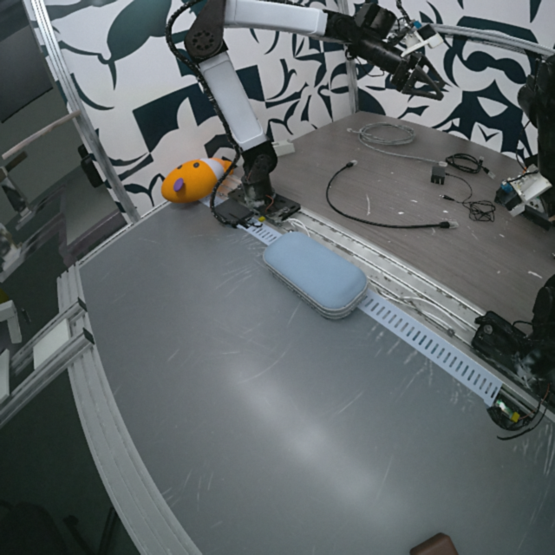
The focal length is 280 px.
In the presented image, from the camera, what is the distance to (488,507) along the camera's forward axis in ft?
0.558

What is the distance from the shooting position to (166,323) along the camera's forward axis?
44.6cm

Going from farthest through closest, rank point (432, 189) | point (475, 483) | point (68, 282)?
point (68, 282) → point (432, 189) → point (475, 483)

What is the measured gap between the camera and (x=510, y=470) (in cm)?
18.9

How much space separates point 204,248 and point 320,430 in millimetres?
415

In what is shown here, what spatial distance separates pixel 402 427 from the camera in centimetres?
27.3

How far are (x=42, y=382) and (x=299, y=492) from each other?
1.736 ft

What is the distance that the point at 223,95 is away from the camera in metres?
0.411

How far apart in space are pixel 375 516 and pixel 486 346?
25.7 cm

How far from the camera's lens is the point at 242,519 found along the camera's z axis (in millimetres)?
231

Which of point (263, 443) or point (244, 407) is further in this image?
point (244, 407)

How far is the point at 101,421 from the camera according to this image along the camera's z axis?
347 mm

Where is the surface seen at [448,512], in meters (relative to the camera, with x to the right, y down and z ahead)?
(0.194, 0.265, 0.186)

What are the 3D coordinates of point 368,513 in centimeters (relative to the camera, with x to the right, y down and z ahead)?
(10.0, 26.1, 21.3)

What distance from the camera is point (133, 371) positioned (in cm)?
39.2

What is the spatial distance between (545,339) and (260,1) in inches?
24.92

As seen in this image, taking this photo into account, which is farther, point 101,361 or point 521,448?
point 101,361
